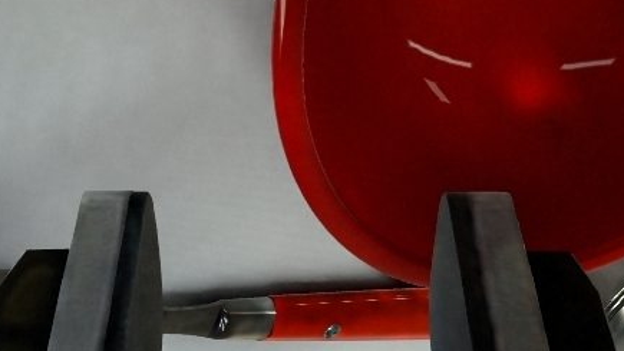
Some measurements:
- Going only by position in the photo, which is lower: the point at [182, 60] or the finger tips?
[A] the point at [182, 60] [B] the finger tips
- [B]
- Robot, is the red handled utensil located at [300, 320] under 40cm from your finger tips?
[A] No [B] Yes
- [B]
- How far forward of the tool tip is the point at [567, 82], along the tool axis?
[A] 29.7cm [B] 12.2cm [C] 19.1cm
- [B]
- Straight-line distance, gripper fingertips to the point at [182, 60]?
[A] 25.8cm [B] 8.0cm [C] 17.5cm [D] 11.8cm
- [D]
